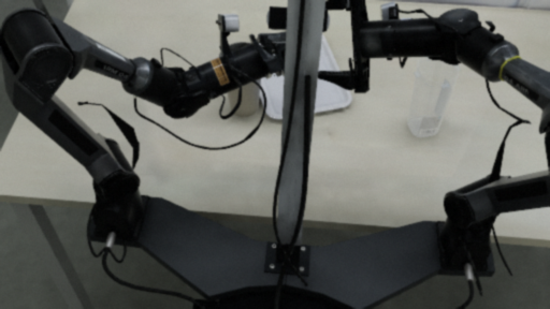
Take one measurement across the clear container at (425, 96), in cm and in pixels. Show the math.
True span ≈ 7.3 cm
Edges: (412, 92), (447, 104)
Apparent span = √((447 − 412)² + (104 − 92)²) = 37 px
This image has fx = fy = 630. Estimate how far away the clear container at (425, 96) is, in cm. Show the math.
Distance = focal length × true span / apparent span = 630 × 7.3 / 37 = 124.3 cm
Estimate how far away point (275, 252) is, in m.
1.090
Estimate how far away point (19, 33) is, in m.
0.783
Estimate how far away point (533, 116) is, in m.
1.350
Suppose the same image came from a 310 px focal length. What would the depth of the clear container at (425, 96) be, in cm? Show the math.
Distance = focal length × true span / apparent span = 310 × 7.3 / 37 = 61.2 cm
